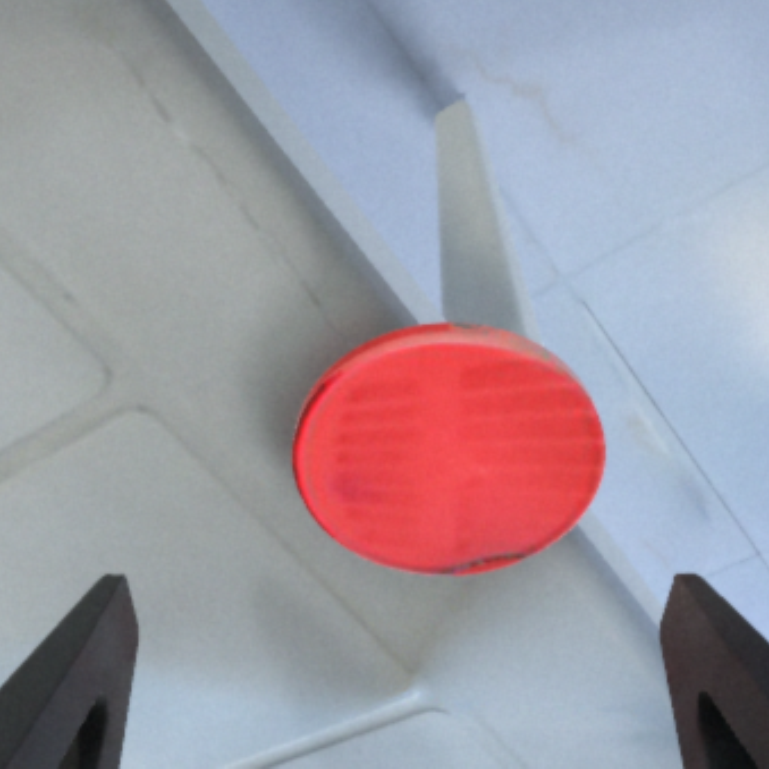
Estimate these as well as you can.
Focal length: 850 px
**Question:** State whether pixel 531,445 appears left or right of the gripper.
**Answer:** Right.

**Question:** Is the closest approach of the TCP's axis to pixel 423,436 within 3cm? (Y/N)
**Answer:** Y.

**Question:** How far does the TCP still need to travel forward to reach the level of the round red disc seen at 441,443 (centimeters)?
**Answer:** Approx. 2.2cm.

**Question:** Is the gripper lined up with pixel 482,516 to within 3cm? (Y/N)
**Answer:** Y.

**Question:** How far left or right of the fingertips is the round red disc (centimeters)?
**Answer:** 0.7cm to the right.

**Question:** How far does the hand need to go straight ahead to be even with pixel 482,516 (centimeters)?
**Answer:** Approx. 2.0cm.

